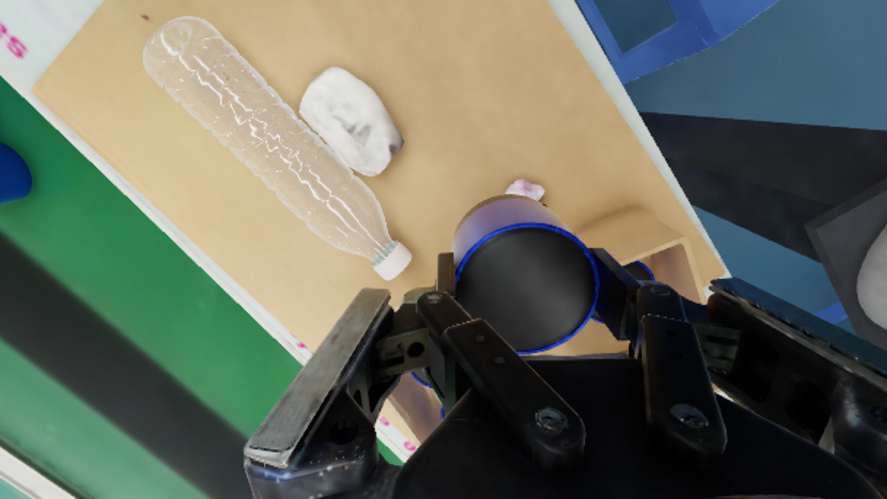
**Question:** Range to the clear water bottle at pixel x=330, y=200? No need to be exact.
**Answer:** 0.28 m.

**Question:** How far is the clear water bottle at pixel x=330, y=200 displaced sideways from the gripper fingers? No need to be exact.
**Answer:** Left by 0.12 m.

